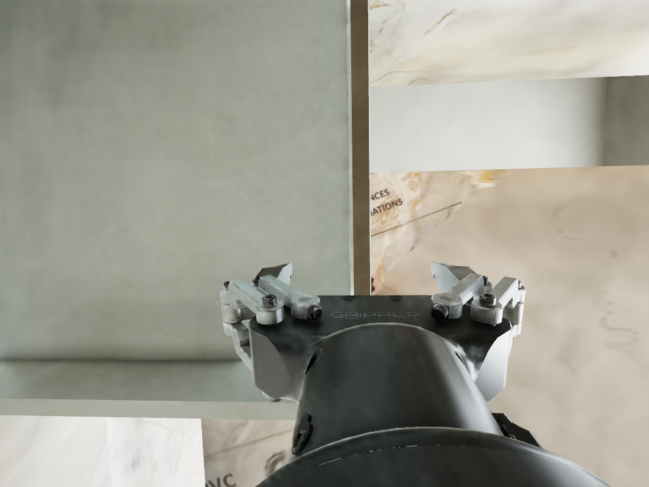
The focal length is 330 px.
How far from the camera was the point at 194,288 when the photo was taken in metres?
0.405

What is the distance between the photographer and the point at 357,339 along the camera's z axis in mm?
85

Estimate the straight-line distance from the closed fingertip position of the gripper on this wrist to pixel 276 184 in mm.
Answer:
192

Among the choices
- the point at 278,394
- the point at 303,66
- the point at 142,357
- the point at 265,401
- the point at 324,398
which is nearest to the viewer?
the point at 324,398

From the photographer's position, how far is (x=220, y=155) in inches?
15.28

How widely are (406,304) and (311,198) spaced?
27.1 centimetres

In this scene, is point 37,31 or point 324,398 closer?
point 324,398

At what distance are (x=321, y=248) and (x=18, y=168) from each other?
1.265 ft

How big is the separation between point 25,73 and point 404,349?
0.541 m

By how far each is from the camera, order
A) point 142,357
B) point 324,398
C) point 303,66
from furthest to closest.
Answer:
point 142,357
point 303,66
point 324,398

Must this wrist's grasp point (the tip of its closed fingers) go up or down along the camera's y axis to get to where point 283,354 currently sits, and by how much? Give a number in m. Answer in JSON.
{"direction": "down", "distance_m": 0.023}

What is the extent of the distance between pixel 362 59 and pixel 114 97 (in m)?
0.320

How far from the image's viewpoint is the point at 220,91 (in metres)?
0.382

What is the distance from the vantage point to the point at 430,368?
2.81 inches

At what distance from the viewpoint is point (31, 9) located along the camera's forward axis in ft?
1.265

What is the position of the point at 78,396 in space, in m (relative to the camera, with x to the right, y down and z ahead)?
(-0.251, 0.156, 0.336)

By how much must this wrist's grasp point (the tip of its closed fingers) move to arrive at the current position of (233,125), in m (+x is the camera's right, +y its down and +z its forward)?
(-0.131, -0.151, 0.150)

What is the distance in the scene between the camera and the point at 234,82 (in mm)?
380

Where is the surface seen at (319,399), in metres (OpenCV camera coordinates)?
(-0.001, 0.034, 0.071)

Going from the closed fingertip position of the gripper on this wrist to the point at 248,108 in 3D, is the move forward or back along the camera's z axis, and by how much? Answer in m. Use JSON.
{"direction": "forward", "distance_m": 0.148}

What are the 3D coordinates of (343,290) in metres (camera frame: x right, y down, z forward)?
(0.022, 0.057, 0.394)

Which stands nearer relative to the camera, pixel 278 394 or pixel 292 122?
pixel 278 394

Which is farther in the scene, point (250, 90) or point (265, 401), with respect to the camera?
point (250, 90)

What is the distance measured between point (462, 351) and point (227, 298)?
102mm

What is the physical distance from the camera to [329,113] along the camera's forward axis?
377 mm

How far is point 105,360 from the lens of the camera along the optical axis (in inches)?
16.49

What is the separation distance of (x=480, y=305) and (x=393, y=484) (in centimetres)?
9.2
